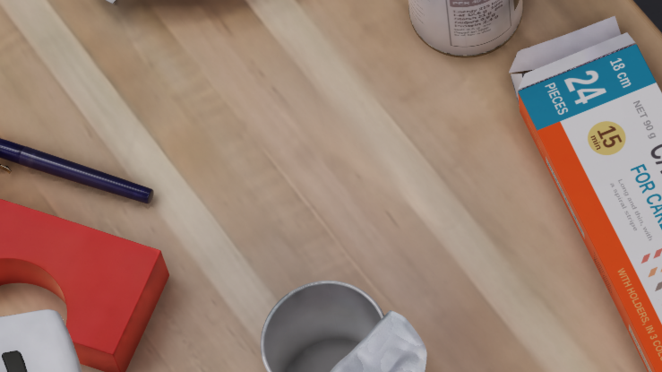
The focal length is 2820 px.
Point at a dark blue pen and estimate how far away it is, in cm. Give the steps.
Pixel: (33, 160)
Opposite edges: (20, 154), (152, 198)
Size in pixels = √((152 - 20)² + (198 - 154)²) = 139 px
Actual size ≈ 9.1 cm
Depth = focal length × actual size / size in pixels = 2820 × 9.1 / 139 = 184.6 cm
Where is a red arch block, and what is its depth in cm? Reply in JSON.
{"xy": [116, 267], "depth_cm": 173.7}
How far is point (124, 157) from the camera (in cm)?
181.0
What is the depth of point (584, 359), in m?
1.732
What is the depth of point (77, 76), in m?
1.838
